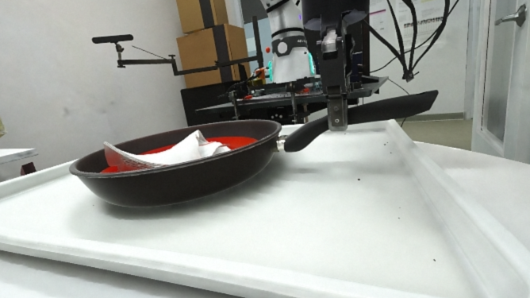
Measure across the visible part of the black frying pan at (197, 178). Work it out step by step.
True span ≈ 27.6 cm
Edges: (85, 184), (315, 138)
Span in pixels = √((315 - 85)² + (184 - 138)²) = 235 px
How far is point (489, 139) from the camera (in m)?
1.48
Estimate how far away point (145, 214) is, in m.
0.27
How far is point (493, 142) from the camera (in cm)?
141.3
